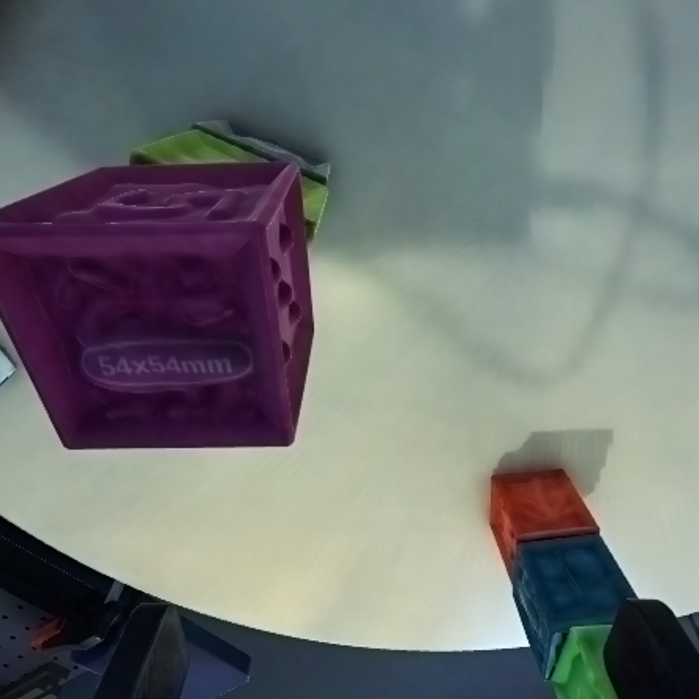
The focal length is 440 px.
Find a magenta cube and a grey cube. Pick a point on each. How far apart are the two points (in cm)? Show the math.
Magenta cube: pixel (104, 327), depth ≈ 9.0 cm
Grey cube: pixel (269, 150), depth ≈ 18.9 cm
Offset in the image plane ≈ 8.0 cm
Depth offset = 18.9 - 9.0 = 9.9 cm
Straight-line distance = √(offset in the image plane² + depth offset²) = √(8.0² + 9.9²) = 12.7 cm
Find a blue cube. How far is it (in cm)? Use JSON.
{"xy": [565, 576], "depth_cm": 26.2}
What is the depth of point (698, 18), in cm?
20.1
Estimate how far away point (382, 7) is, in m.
0.195
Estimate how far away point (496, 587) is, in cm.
39.9
